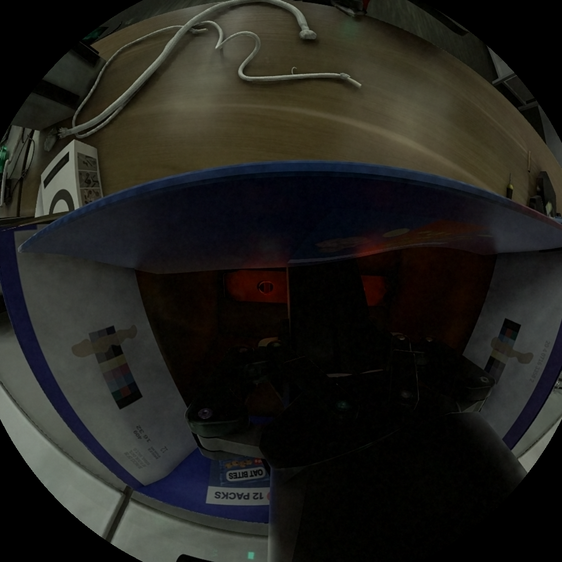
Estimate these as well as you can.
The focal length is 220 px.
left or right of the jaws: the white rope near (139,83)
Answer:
left
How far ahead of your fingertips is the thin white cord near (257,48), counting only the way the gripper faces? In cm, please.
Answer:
7.7 cm
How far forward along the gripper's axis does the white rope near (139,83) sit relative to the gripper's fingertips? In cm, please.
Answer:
8.4 cm
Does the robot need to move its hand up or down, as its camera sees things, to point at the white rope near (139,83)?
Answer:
up
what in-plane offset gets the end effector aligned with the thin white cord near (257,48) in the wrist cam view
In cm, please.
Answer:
6.9 cm left / 33.7 cm up
